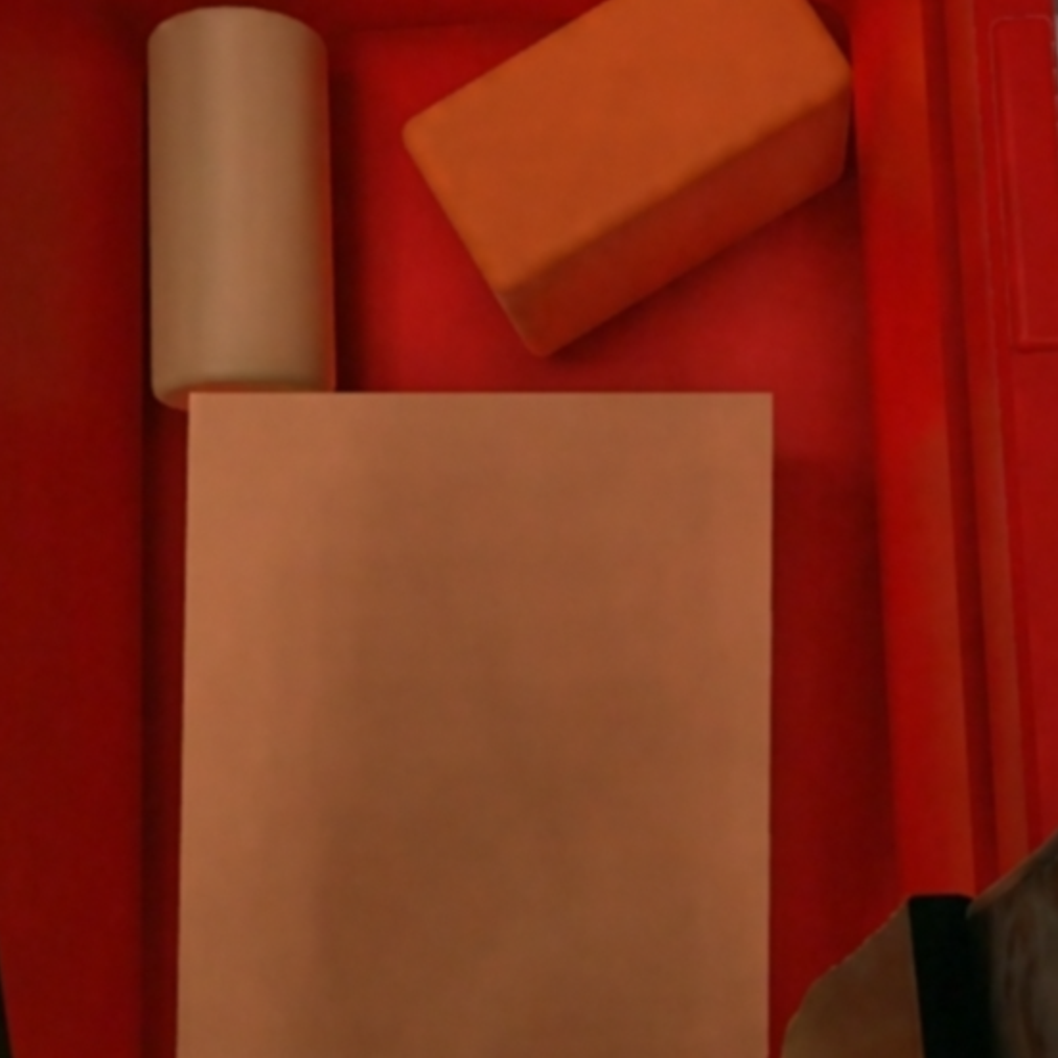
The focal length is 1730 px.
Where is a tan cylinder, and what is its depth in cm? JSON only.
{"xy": [209, 286], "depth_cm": 19.3}
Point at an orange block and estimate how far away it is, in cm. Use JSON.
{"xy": [648, 102], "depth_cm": 17.9}
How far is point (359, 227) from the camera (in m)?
0.213
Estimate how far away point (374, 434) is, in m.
0.177
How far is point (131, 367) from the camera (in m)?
0.210
